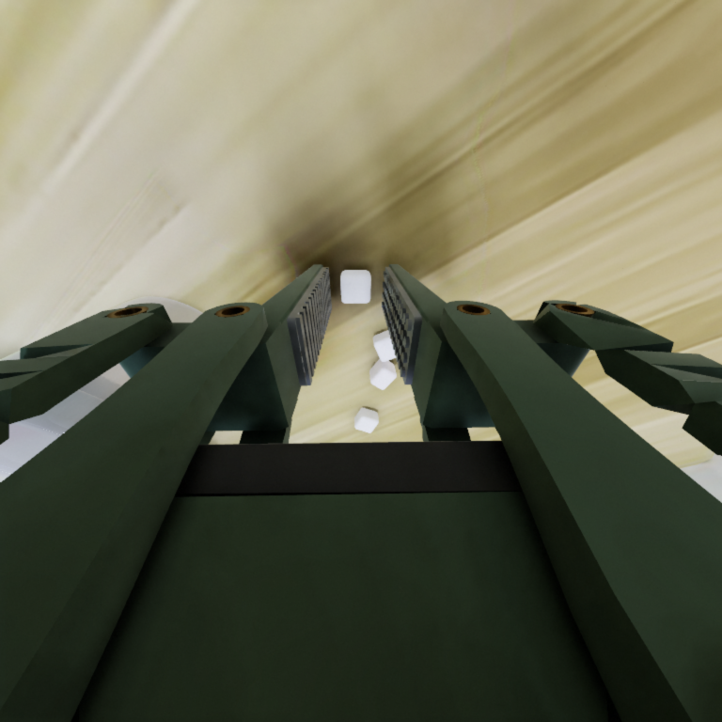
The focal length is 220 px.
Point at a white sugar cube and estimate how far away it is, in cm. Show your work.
Location: (356, 291)
Edge pixels: (355, 270), (355, 303)
Span in the image = 303 - 270 = 33 px
Real span: about 1.7 cm
Depth = focal length * real span / span in the image = 220 * 1.7 / 33 = 11.3 cm
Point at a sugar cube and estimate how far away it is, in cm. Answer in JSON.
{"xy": [384, 369], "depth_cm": 14.1}
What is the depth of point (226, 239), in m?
0.113
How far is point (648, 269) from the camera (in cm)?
12.4
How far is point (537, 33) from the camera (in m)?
0.079
